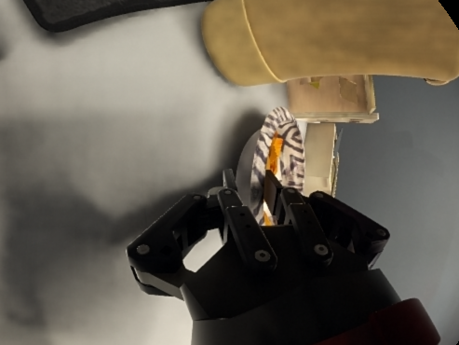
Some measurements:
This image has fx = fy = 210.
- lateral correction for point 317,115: right 5 inches
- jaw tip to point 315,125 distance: 12 inches
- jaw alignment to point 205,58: left 1 inch and up 4 inches
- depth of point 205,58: 6 inches
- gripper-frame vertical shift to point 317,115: up 2 inches
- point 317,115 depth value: 10 inches
